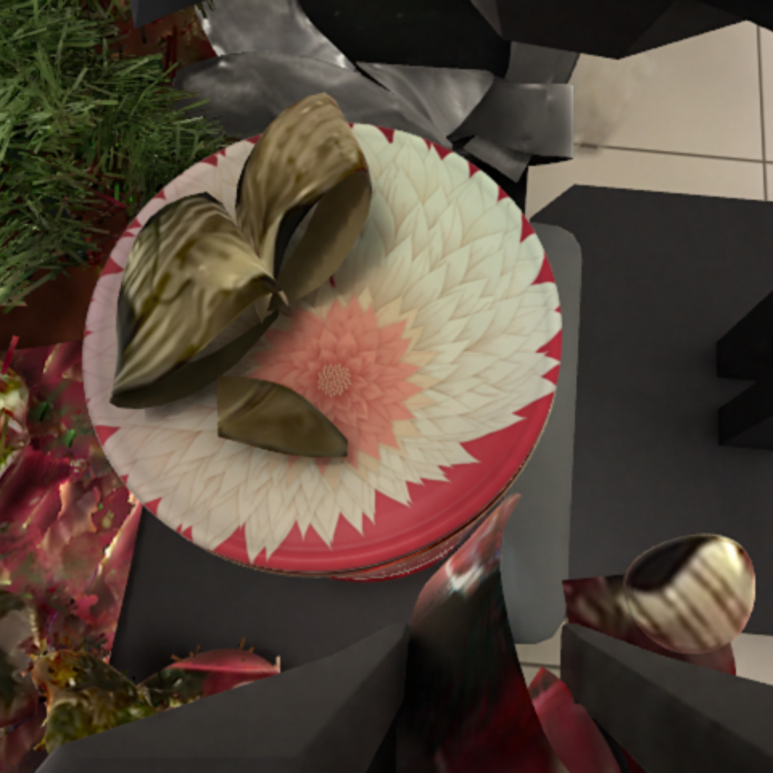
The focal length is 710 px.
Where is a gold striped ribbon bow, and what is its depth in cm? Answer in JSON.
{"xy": [303, 161], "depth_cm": 21.1}
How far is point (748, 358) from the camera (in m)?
0.882
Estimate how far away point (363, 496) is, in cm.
22.2
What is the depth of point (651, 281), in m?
0.998
